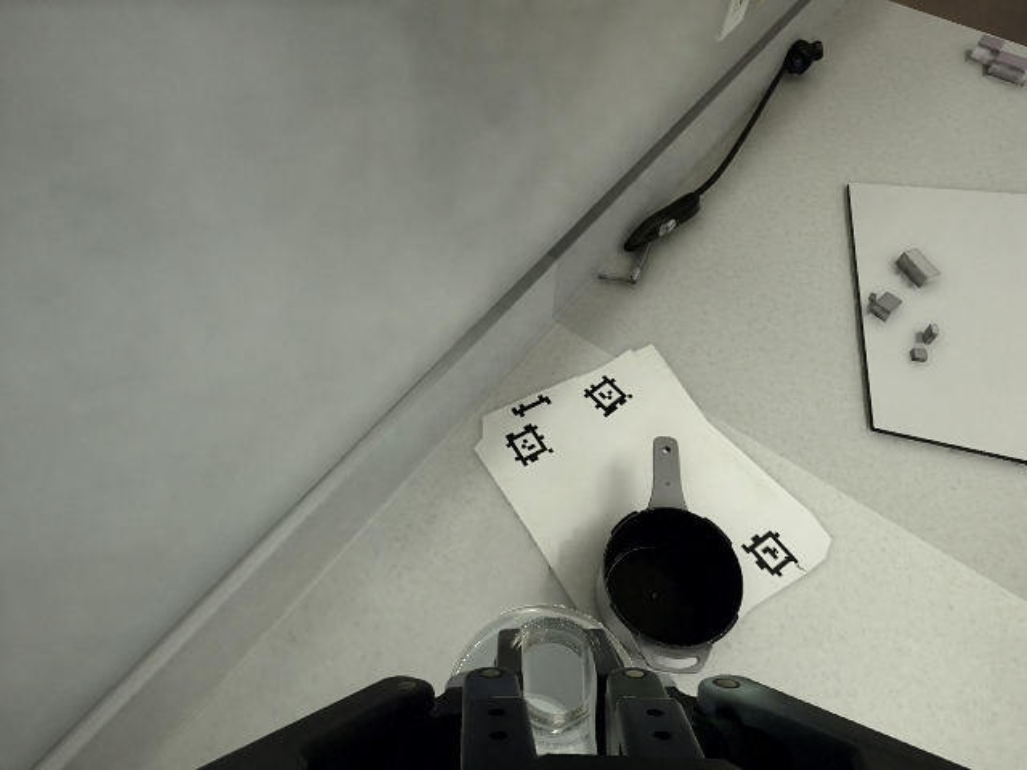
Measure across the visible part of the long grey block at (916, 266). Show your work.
Physical size ≈ 5.0 cm
Edges: (902, 253), (933, 283)
Size in the image = √((933 - 902)² + (283 - 253)²) = 43 px
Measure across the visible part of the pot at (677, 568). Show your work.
Physical size ≈ 11.4 cm
Edges: (611, 529), (742, 590)
Size in the image = √((742 - 611)² + (590 - 529)²) = 145 px
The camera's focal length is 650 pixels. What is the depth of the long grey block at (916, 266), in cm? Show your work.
Distance from the camera = focal length · physical size / size in the image = 650 · 5.0 / 43 = 75.6 cm
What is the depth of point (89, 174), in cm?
25.7
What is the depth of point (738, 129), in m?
0.949
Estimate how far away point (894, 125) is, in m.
0.955
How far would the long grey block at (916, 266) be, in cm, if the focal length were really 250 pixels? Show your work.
Distance from the camera = focal length · physical size / size in the image = 250 · 5.0 / 43 = 29.1 cm
